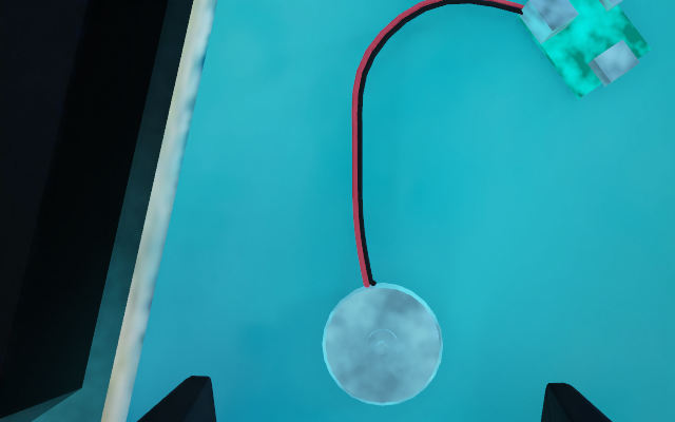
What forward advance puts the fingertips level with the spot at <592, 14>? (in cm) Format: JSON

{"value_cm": 8.9}

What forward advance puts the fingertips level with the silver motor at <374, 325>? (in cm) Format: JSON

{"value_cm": 4.4}

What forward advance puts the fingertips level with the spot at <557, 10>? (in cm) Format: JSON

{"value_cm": 8.1}

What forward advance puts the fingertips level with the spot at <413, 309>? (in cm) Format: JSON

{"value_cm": 4.6}

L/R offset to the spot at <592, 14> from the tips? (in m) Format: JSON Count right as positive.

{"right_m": 0.045}

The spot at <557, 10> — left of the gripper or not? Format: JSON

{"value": false}

